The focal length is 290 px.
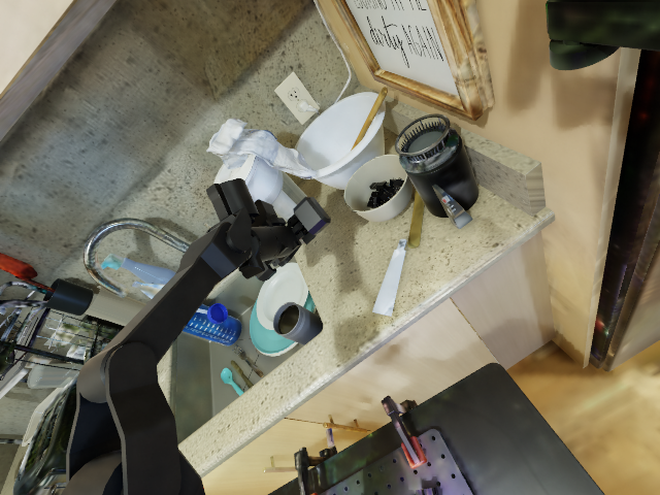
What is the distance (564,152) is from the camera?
364 millimetres

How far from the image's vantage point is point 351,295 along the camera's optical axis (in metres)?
0.63

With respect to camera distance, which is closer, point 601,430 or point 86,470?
point 86,470

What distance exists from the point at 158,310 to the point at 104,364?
5.9 cm

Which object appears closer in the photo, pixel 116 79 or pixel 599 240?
pixel 599 240

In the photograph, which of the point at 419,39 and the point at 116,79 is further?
the point at 116,79

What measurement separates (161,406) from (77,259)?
914 mm

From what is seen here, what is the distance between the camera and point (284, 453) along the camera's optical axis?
0.79 meters

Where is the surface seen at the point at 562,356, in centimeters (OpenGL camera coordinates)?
(86.6, -40.5, -108.5)

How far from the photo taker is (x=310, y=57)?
0.78 meters

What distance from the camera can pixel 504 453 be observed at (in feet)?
1.37

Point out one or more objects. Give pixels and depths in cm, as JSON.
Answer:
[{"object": "small beige bowl", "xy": [384, 172], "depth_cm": 70.7}, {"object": "white towel", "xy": [237, 144], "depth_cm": 63.2}, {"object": "wire dish rack", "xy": [23, 348], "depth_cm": 74.7}]

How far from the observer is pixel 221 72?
2.386 feet

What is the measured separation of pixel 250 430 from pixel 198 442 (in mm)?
163

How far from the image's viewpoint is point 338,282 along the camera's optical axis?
66.6cm

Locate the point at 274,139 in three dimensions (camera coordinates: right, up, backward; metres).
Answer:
(-0.130, 0.253, -0.685)

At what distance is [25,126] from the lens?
0.66m

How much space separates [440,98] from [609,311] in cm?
60.2
